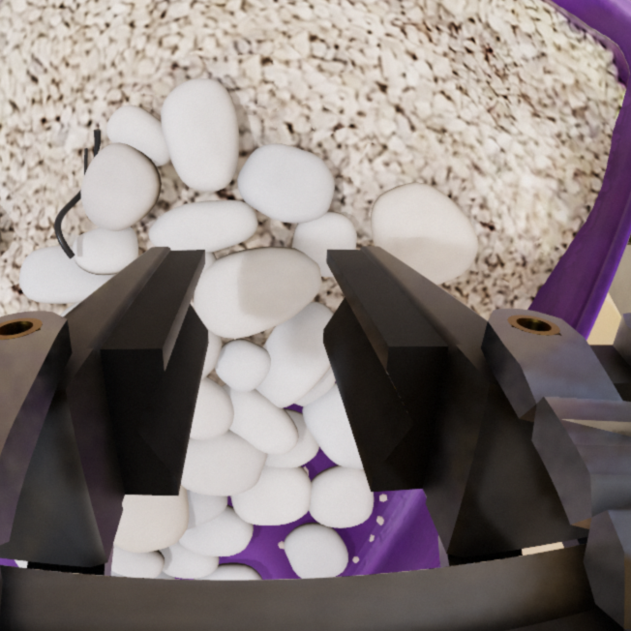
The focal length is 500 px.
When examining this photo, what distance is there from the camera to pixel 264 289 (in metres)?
0.145

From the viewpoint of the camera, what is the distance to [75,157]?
0.476 feet

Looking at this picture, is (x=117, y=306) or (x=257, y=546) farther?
(x=257, y=546)

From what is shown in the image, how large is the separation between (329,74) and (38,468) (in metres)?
0.129

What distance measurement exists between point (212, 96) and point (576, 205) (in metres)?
0.118

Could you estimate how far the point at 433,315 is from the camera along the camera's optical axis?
67mm

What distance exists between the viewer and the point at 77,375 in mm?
46

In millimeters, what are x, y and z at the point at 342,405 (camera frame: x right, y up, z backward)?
(9, -31, -173)

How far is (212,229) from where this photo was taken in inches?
5.49

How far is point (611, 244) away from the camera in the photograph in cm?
13.8

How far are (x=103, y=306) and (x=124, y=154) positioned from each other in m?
0.081

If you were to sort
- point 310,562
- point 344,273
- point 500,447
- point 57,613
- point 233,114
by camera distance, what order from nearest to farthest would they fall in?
point 57,613, point 500,447, point 344,273, point 233,114, point 310,562

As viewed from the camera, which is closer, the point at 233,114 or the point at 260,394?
the point at 233,114

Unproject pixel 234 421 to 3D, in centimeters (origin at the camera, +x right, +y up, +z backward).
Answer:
(-2.7, -3.5, -16.5)

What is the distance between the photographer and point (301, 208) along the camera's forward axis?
0.462 feet

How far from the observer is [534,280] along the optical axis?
0.163 meters

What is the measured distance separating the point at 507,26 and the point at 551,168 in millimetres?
52
